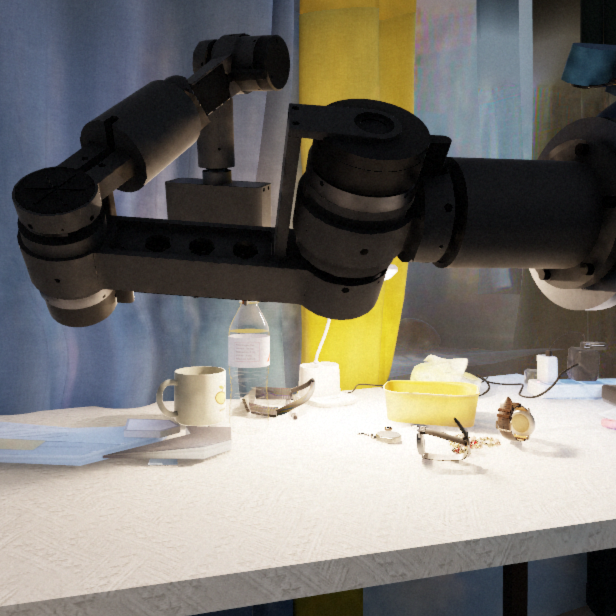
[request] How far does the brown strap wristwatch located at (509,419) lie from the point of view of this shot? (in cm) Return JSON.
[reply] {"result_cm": 81.9}
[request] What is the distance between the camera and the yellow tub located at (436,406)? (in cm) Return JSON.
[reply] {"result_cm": 92.3}
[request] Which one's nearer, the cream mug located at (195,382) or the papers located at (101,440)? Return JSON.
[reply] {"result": "papers"}
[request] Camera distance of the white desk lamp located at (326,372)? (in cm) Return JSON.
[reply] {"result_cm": 109.2}
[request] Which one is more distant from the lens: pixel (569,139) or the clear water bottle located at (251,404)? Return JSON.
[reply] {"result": "clear water bottle located at (251,404)"}
